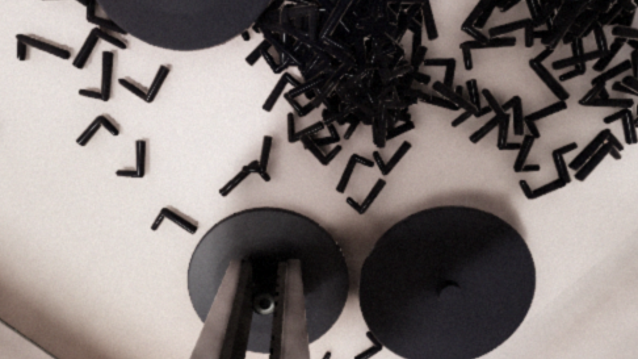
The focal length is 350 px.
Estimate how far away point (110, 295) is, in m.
0.141
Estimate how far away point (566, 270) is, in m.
0.139
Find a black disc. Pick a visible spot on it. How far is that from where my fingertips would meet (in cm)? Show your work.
Where the fingertips would meet: at (265, 288), depth ≈ 12.7 cm
Black disc: at (470, 293), depth ≈ 12.5 cm
Forward = object depth − fingertip depth = 12.5 − 12.7 = -0.2 cm
Right of the fingertips ≈ 7.4 cm
Down from the fingertips ≈ 0.1 cm
Straight-line distance = √(forward² + right² + down²) = √((-0.2)² + 7.4² + 0.1²) = 7.4 cm
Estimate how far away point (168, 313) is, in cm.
14.3
